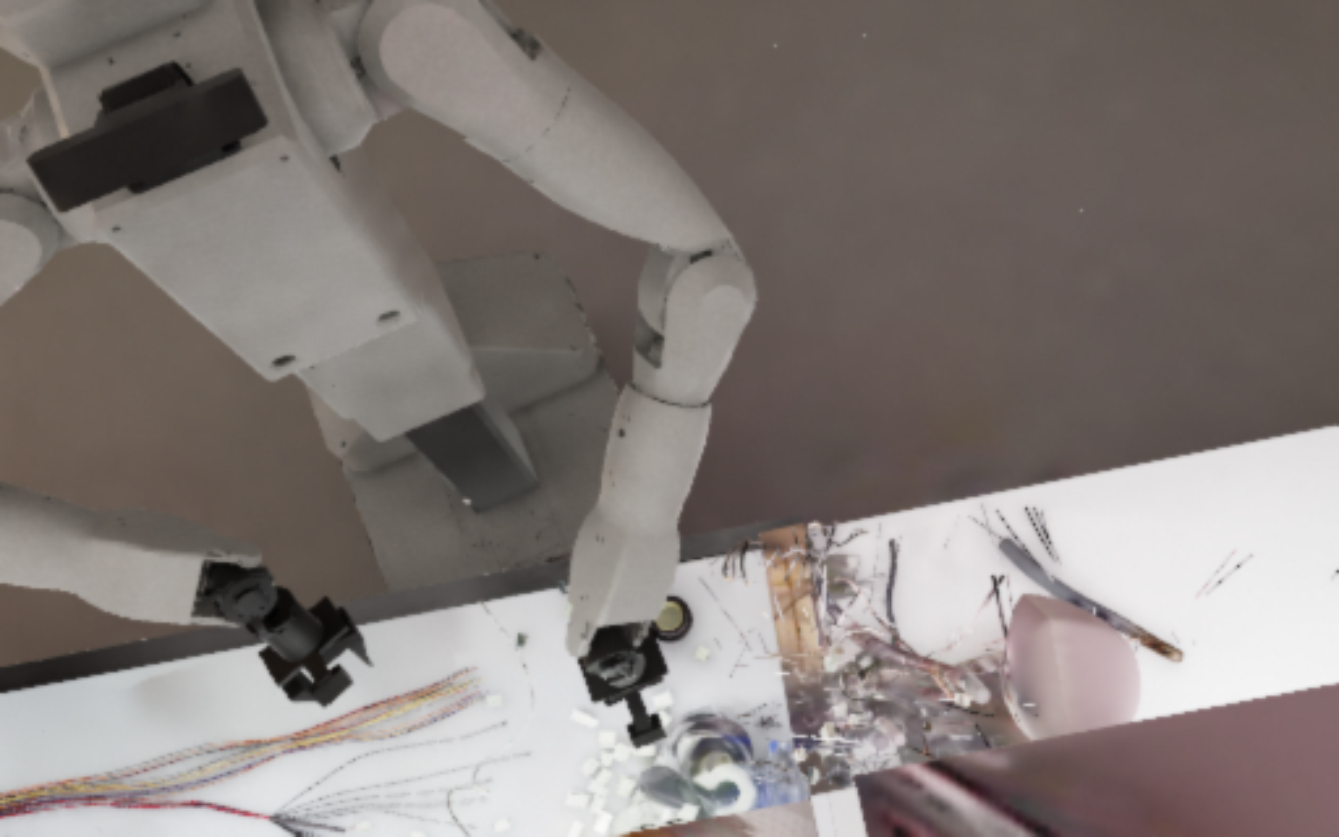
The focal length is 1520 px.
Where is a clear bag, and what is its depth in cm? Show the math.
Pixel: (720, 780)
Edges: (690, 788), (743, 745)
Span in pixels = sqrt((743 - 690)**2 + (788 - 745)**2) = 68 px
Physical span ~ 8.5 cm
Distance = focal length * physical span / span in pixels = 1520 * 8.5 / 68 = 190.0 cm
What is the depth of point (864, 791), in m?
1.564
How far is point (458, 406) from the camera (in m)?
2.086
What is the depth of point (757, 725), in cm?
194.5
